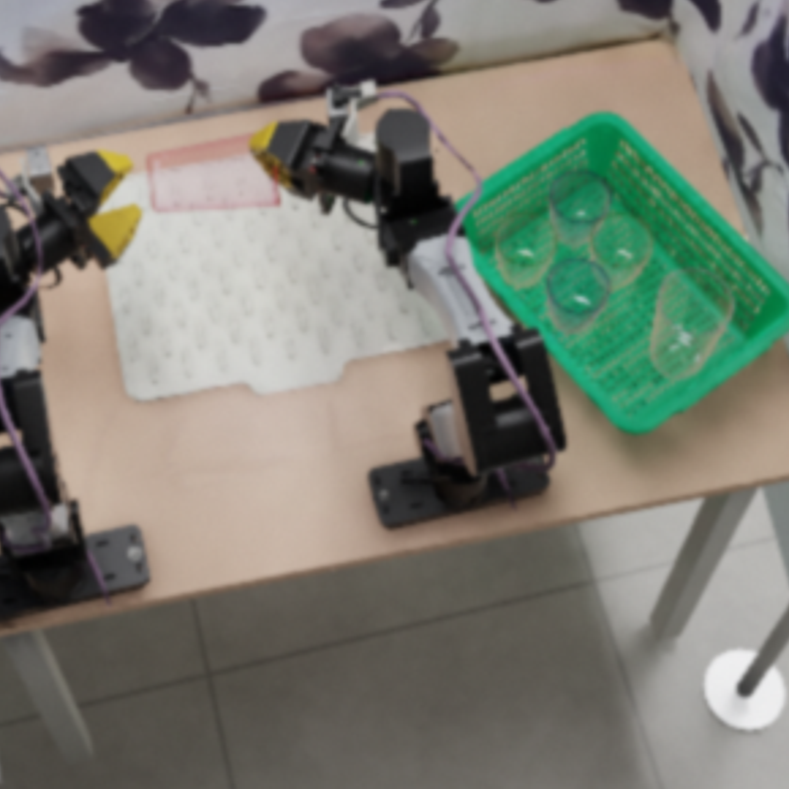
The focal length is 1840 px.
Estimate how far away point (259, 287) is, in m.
2.240
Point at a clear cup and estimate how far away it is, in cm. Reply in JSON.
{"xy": [700, 325], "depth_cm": 216.5}
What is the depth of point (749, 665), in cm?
263.1
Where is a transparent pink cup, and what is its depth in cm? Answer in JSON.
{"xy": [221, 178], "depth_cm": 199.0}
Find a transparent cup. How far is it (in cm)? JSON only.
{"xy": [572, 300], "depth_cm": 221.8}
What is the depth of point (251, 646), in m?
2.768
